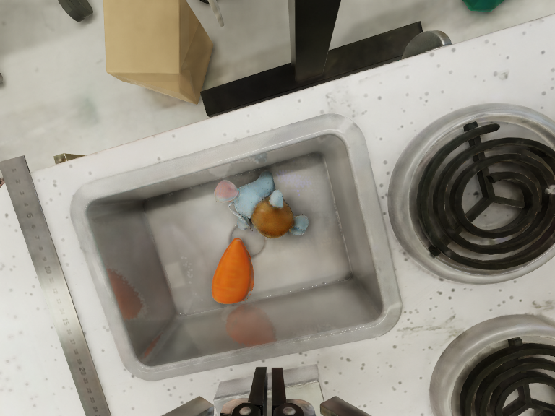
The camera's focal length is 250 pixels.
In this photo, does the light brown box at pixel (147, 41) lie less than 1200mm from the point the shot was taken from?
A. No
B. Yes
B
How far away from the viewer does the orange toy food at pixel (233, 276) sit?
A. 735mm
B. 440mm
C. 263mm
C
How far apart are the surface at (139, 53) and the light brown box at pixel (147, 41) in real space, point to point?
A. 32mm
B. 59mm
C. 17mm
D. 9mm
A
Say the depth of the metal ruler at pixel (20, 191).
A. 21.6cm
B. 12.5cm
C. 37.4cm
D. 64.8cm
A
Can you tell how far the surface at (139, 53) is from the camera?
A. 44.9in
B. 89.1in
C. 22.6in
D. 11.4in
C
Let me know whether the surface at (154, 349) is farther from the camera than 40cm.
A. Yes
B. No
B
